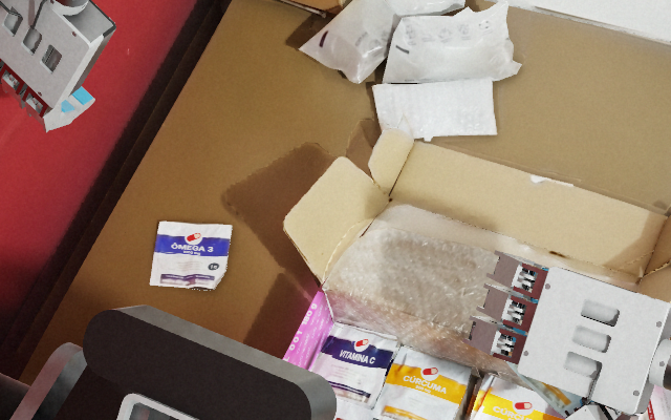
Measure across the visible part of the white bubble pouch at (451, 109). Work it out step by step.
Actual size ~ 14.0 cm
Edges: (377, 114), (493, 107)
Size in the image = sqrt((493 - 377)**2 + (114 - 107)**2) = 116 px
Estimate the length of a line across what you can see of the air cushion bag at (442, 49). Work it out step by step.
Actual size ~ 15.0 cm
Edges: (387, 60), (509, 38)
Size in the image = sqrt((509 - 387)**2 + (60 - 38)**2) = 124 px
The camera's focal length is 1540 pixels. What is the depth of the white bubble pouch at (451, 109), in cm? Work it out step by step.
Distance from the camera = focal length * actual size / size in the image = 1540 * 14.0 / 116 = 185.9 cm
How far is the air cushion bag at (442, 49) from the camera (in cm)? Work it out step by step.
Distance from the camera = focal length * actual size / size in the image = 1540 * 15.0 / 124 = 186.3 cm
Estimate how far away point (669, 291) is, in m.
1.610
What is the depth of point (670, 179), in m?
1.782
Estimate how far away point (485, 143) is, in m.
1.842
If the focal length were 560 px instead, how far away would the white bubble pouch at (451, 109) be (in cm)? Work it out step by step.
Distance from the camera = focal length * actual size / size in the image = 560 * 14.0 / 116 = 67.6 cm
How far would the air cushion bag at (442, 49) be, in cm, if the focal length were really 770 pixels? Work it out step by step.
Distance from the camera = focal length * actual size / size in the image = 770 * 15.0 / 124 = 93.1 cm
